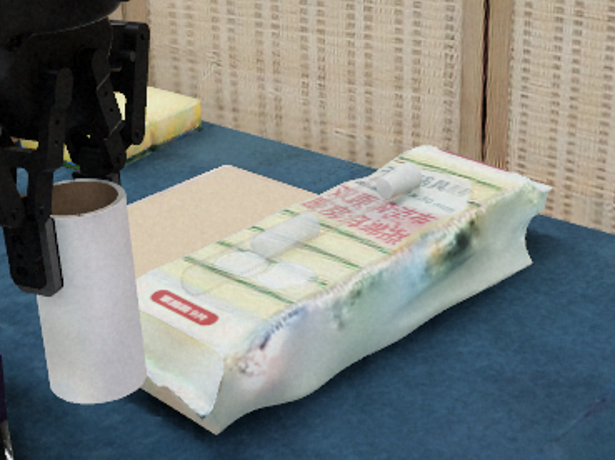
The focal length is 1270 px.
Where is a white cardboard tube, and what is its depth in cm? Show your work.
Pixel: (105, 347)
Edge pixels: (73, 180), (100, 403)
Size in pixels = √((100 − 73)² + (403 − 180)²) = 225 px
Physical size ≈ 10.6 cm
Distance = focal length × physical size ÷ size in pixels = 1270 × 10.6 ÷ 225 = 59.8 cm
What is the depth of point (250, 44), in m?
1.608
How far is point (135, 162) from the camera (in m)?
1.158
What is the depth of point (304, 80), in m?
1.596
